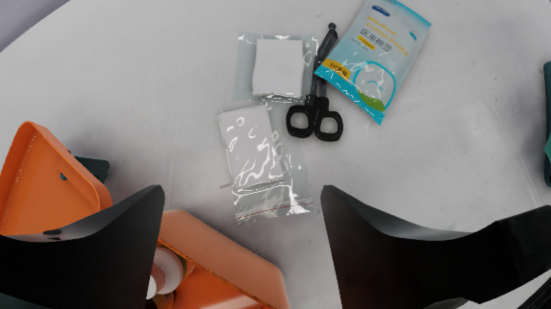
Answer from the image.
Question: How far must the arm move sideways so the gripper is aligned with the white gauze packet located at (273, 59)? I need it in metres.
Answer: 0.035 right

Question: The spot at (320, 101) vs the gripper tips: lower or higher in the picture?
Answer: Higher.

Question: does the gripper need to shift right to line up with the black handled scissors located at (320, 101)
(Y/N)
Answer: Y.

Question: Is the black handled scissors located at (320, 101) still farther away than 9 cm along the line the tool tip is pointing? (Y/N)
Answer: Y.

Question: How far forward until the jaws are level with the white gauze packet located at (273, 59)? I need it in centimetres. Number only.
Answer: 19.5

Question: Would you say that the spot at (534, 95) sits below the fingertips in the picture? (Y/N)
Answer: N.

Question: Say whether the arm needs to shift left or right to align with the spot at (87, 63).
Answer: left

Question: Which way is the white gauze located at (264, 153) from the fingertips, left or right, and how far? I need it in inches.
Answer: 1.0 right

